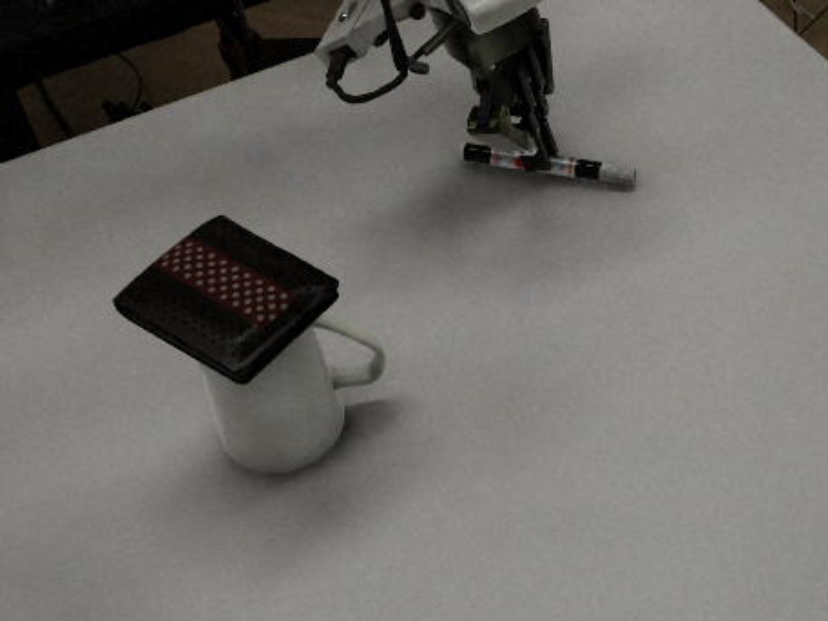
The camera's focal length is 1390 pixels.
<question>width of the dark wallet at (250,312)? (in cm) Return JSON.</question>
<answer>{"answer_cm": 10.3}</answer>
